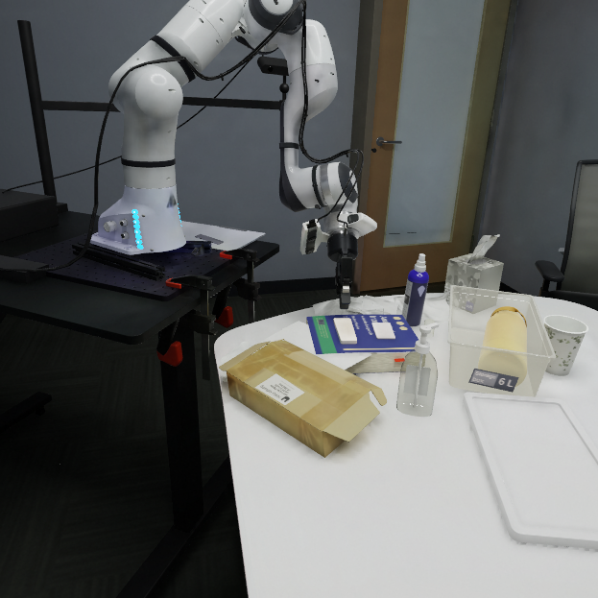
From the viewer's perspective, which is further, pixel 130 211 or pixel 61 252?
pixel 61 252

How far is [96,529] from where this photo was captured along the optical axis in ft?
5.053

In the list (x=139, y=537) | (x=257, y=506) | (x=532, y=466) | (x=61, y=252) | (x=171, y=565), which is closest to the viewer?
(x=257, y=506)

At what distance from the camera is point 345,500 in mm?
708

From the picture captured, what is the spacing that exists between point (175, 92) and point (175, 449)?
888mm

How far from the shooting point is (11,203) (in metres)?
1.333

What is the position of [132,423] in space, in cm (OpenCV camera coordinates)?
(-66.4, 49.9, 200.6)

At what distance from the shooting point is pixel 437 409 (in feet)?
2.991

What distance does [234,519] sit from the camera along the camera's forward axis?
157.5 centimetres

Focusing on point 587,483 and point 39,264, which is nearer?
point 587,483

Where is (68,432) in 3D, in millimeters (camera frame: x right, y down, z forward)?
(-892, 515, 1953)

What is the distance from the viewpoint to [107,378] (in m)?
2.305

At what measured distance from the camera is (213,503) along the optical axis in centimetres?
152.1

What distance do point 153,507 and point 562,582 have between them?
133.4cm

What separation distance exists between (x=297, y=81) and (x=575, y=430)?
2.958ft

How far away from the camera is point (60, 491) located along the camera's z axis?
1.676 m

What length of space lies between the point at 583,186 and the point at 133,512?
215.2cm
